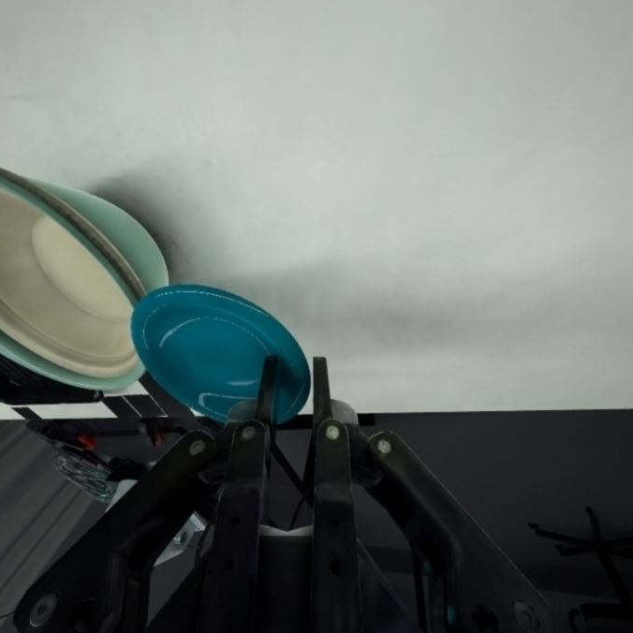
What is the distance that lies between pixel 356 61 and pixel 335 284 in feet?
0.440

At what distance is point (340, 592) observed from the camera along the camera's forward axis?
64 millimetres

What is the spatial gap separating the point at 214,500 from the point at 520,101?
0.812 metres

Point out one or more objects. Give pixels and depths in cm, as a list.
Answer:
- small teal plate (216, 364): 15.5 cm

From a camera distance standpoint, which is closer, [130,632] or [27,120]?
[130,632]

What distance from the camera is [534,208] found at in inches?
6.98

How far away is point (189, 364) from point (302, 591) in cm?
12.3

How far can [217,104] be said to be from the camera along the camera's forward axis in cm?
17.0

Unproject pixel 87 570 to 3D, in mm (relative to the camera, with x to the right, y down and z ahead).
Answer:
(-60, 67, 68)

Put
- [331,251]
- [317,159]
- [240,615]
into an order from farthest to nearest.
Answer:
[331,251]
[317,159]
[240,615]

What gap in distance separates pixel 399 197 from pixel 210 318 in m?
0.142

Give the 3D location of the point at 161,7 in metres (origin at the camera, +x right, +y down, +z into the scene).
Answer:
(-0.085, -0.168, 0.150)

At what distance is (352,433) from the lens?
0.356 ft

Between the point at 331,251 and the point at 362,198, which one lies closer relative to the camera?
the point at 362,198

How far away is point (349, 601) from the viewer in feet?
0.208

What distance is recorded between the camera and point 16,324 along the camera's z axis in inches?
8.09

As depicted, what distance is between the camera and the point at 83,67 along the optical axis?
17.0 centimetres

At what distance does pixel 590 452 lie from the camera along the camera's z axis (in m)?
1.400
